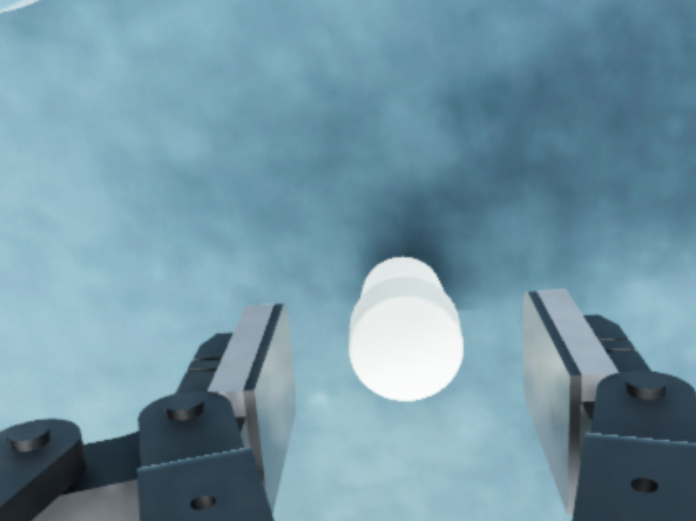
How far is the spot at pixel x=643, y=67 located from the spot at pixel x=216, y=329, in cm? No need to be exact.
10
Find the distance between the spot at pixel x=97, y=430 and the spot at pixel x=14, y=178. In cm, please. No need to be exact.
6
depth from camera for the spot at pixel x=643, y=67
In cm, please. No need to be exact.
17
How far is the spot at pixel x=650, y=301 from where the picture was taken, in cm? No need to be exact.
18
